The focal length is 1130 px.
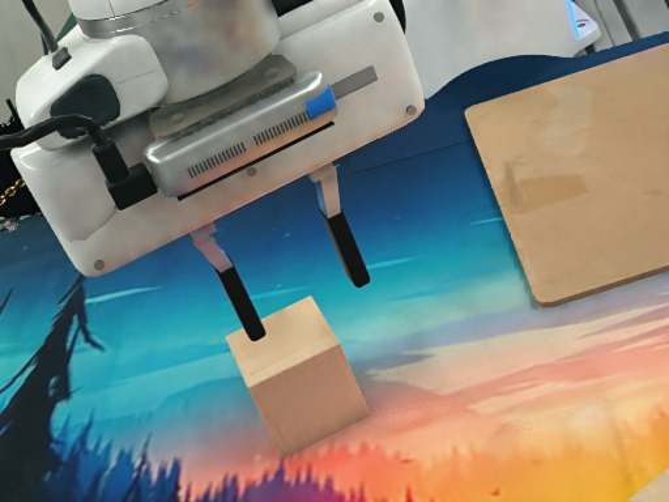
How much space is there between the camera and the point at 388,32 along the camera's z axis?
1.829 feet

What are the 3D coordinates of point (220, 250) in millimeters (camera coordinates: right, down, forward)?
(-60, 0, 588)

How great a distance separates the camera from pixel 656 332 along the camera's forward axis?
65.4 cm

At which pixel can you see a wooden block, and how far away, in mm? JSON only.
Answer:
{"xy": [290, 375], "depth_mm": 646}

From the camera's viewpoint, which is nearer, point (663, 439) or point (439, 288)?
point (663, 439)

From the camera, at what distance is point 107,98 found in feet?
1.67

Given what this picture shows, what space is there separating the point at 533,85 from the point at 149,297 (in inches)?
14.27

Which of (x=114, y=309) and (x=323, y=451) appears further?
(x=114, y=309)

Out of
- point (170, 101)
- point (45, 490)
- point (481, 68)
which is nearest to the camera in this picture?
point (170, 101)

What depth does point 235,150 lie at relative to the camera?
0.51 meters

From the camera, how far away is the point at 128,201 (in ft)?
1.67

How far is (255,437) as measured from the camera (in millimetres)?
696

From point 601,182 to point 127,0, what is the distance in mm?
412

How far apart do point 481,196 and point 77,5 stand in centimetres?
40.4

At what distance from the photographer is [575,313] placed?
692mm

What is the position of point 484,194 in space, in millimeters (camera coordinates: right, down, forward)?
(111, -42, 837)

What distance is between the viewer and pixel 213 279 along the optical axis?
86.6 centimetres

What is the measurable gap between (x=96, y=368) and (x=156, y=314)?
0.06 meters
